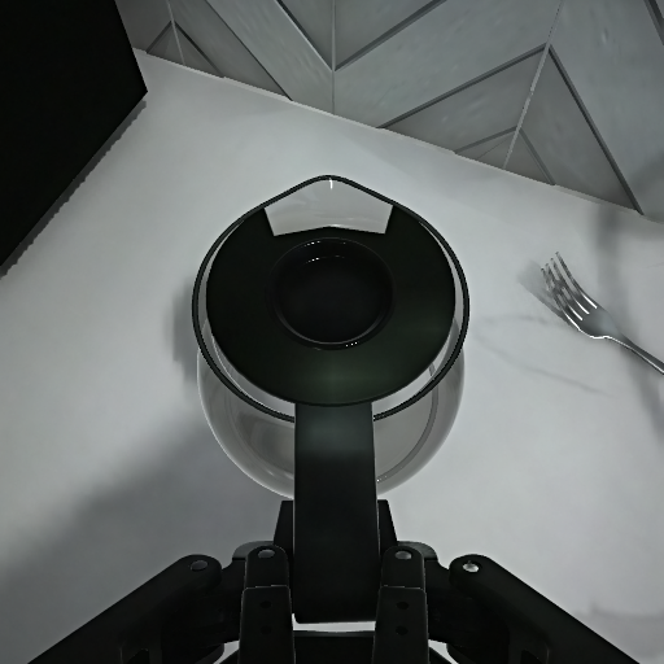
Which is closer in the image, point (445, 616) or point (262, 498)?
point (445, 616)

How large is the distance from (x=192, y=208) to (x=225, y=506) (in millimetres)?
227

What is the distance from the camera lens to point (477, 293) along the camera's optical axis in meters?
0.390

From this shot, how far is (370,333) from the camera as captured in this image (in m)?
0.192

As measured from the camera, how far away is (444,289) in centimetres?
20.0

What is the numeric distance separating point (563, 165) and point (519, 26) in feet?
0.362

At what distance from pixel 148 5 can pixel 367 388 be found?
1.433ft

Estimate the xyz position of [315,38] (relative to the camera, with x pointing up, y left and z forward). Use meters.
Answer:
(0.220, 0.012, 0.419)

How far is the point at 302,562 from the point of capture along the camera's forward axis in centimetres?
16.1

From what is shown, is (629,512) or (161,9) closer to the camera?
(629,512)

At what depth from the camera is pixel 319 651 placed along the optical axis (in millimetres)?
124

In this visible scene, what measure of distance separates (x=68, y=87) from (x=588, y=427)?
404 millimetres

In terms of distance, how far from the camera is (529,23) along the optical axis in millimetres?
341

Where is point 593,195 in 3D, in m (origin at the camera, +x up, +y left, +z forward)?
(0.104, -0.199, 0.425)

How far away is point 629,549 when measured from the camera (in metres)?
0.311

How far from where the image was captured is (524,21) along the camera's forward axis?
0.341 m

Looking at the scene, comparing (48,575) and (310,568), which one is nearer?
(310,568)

